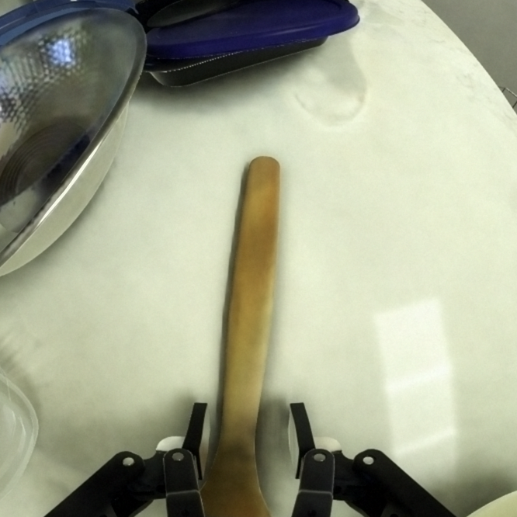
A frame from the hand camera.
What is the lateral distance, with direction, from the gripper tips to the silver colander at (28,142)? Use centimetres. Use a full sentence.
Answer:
Measured sideways from the fingers, the position of the silver colander at (28,142) is 21.7 cm left.
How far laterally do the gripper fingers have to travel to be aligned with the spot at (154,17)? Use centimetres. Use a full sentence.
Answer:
The TCP must translate sideways to align with the spot at (154,17), by 9.5 cm left.
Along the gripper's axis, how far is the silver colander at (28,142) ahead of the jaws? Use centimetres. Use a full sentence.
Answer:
Moving straight along its axis, the tool tip reaches the level of the silver colander at (28,142) after 10.8 cm.
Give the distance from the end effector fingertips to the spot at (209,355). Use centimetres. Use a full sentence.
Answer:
Distance from the claw tips to the spot at (209,355) is estimated at 4.2 cm.
